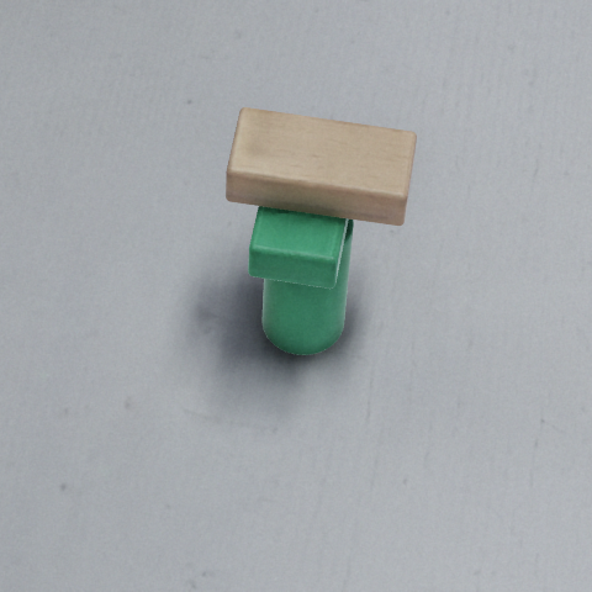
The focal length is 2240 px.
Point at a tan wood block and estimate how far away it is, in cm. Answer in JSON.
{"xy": [320, 167], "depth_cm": 75.1}
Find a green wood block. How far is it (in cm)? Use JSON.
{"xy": [297, 248], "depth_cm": 75.0}
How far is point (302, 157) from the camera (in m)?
0.75
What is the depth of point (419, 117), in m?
0.90
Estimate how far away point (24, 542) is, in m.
0.76
